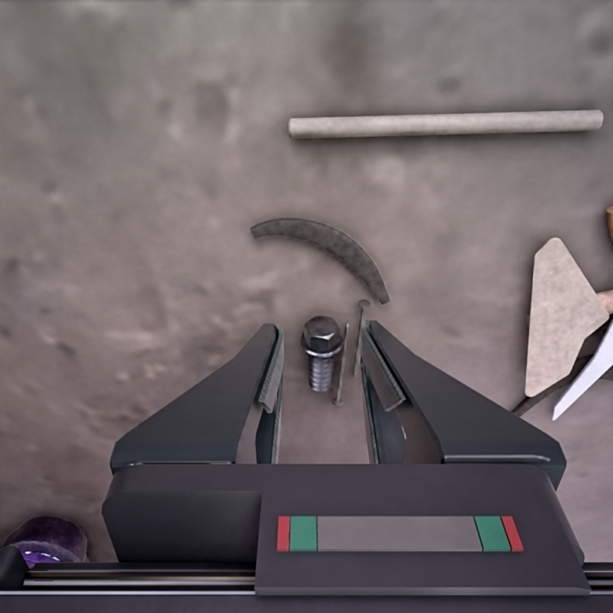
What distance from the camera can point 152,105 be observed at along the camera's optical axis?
141mm

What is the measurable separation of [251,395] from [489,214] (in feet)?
0.313

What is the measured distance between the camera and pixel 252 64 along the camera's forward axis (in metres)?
0.135

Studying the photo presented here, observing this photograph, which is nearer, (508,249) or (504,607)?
(504,607)

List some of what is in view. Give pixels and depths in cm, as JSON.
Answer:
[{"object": "thin wooden stick", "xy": [342, 126], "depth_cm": 13.8}, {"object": "loose nail", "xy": [361, 302], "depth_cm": 17.2}, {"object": "dark curved strip", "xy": [342, 246], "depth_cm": 16.0}, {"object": "bolt", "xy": [325, 336], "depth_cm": 16.6}]

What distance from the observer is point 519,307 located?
17.6 cm

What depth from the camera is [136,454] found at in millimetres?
86

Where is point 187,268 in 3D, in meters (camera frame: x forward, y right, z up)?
(0.168, -0.038, 0.012)

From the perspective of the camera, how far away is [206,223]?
6.27 inches

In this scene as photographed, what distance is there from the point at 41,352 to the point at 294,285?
3.69 inches

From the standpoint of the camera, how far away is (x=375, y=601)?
2.65 inches

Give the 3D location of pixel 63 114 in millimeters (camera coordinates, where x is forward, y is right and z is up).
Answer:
(142, -65, 52)

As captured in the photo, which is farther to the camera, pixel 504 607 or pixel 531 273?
pixel 531 273

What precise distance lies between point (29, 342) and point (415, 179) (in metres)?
0.140

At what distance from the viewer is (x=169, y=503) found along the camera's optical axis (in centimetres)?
8.1

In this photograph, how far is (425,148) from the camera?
14.7cm

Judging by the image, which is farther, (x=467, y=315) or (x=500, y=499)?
(x=467, y=315)

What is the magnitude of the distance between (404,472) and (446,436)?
1.2 cm
